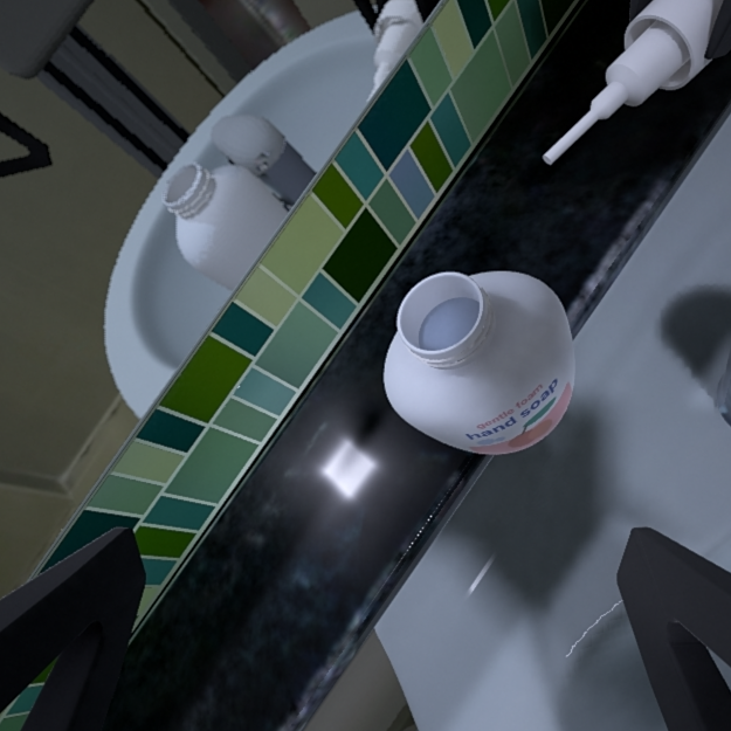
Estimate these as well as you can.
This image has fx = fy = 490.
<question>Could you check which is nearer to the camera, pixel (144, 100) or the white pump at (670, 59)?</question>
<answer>Pixel (144, 100).</answer>
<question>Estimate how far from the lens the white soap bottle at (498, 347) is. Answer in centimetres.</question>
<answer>18.4 cm.</answer>
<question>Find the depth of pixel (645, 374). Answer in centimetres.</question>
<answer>30.1 cm.</answer>
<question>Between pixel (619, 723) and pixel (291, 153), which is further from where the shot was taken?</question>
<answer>Pixel (619, 723).</answer>
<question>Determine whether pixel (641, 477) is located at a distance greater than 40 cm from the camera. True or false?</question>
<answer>False.</answer>
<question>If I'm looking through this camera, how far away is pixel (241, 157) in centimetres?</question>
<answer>22.5 cm.</answer>
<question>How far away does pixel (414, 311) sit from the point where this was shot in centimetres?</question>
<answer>19.9 cm.</answer>
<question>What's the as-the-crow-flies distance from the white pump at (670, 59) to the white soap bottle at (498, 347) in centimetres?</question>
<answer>18.2 cm.</answer>
